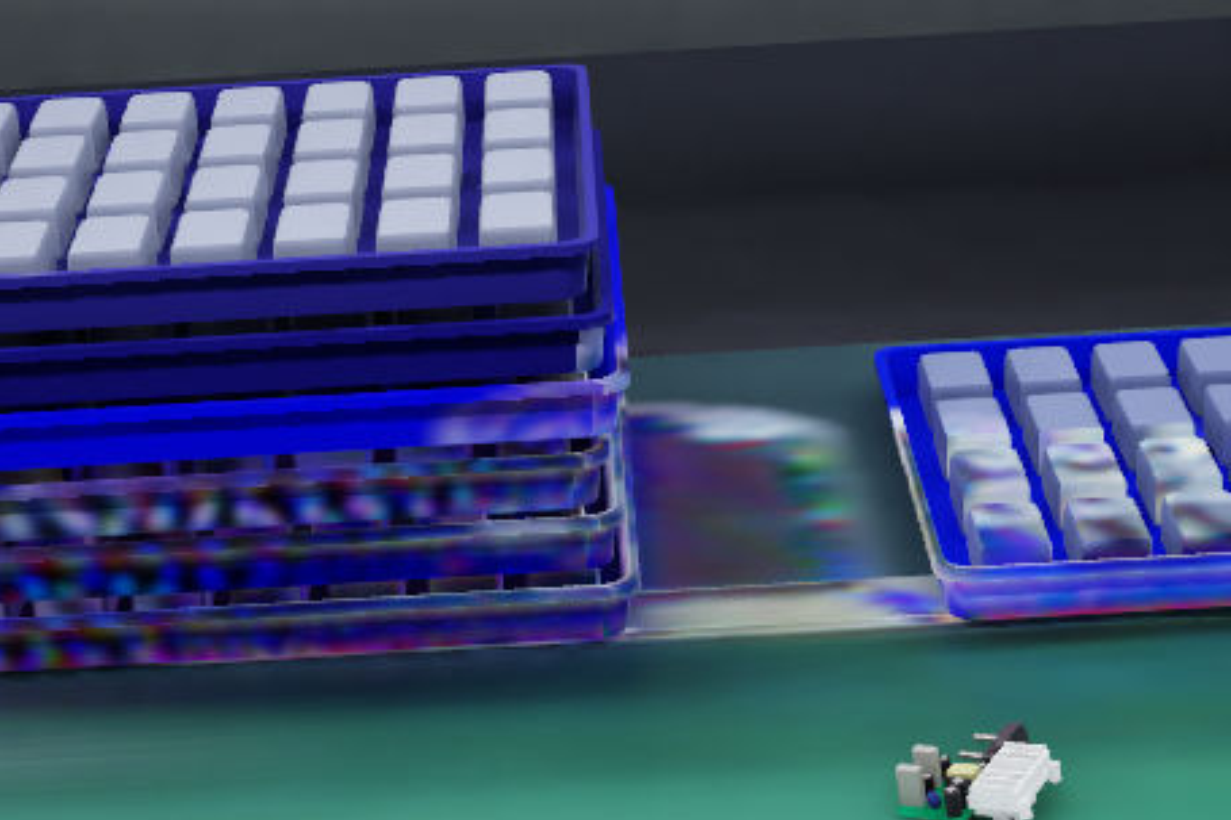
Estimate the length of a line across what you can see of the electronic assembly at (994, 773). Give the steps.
True size ≈ 7.9 cm
Edge pixels: (895, 773), (1060, 773)
Apparent size = 1060 − 895 = 165 px
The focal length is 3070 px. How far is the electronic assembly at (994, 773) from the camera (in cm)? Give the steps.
Distance from the camera = focal length × true size / apparent size = 3070 × 7.9 / 165 = 147.0 cm
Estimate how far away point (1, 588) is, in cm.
165.8
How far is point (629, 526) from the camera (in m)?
1.72
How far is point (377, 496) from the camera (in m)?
1.63
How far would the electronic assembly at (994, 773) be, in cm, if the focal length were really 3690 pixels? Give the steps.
Distance from the camera = focal length × true size / apparent size = 3690 × 7.9 / 165 = 176.7 cm
